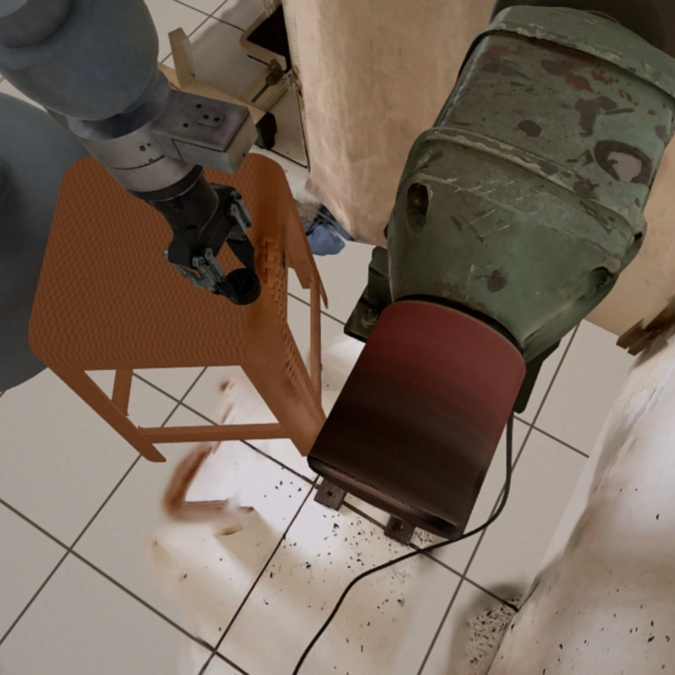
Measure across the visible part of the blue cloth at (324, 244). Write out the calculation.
Physical size: about 8.4 cm
Edges: (309, 229), (335, 254)
Size in the image = sqrt((335 - 309)^2 + (254 - 229)^2) = 36 px
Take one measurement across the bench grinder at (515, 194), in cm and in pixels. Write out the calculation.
Physical size: about 12.0 cm
Edges: (411, 147), (638, 251)
Size in the image = sqrt((638 - 411)^2 + (251 - 147)^2) = 250 px
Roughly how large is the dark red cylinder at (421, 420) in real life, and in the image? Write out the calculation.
Physical size: about 9.7 cm
Edges: (378, 508), (474, 317)
Size in the image = sqrt((474 - 378)^2 + (508 - 317)^2) = 214 px
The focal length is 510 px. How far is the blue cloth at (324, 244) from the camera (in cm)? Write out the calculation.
Distance = focal length * physical size / size in the image = 510 * 8.4 / 36 = 119.0 cm
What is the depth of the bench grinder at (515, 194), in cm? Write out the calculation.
Distance = focal length * physical size / size in the image = 510 * 12.0 / 250 = 24.5 cm
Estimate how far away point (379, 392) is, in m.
0.222
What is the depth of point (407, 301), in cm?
24.4
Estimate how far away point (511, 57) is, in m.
0.258
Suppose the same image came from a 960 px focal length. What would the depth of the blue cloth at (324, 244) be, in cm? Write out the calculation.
Distance = focal length * physical size / size in the image = 960 * 8.4 / 36 = 224.0 cm
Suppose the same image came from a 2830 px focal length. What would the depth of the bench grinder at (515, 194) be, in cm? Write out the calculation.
Distance = focal length * physical size / size in the image = 2830 * 12.0 / 250 = 135.8 cm
